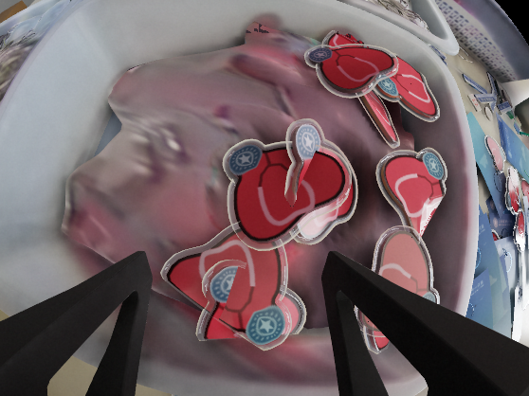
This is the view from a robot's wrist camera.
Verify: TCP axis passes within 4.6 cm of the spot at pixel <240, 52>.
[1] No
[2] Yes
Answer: 1
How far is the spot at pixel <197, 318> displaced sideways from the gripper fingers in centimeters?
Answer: 2 cm left
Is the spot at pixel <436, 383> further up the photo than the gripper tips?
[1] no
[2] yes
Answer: 1
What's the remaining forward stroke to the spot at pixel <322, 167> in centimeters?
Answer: 3 cm
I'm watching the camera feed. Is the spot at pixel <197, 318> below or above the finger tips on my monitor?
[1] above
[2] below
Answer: 2
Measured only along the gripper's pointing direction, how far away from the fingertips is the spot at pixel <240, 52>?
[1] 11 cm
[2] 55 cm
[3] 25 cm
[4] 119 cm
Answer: 1
